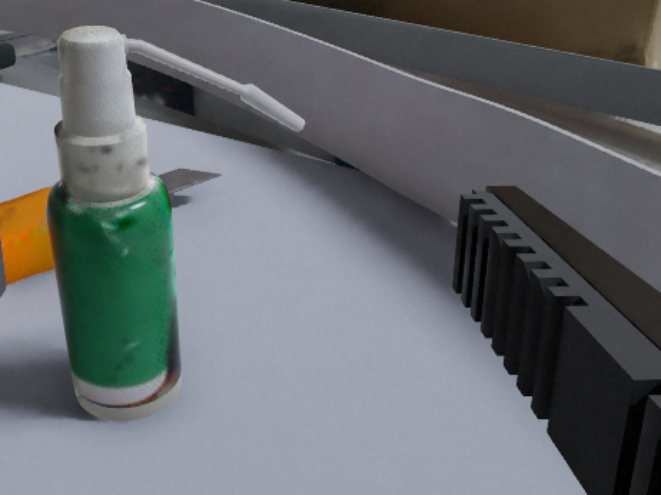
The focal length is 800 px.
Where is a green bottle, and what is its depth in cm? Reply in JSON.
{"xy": [129, 299], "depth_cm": 19.4}
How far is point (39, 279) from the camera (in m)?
0.28
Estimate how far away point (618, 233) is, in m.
0.24
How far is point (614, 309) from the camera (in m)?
0.06
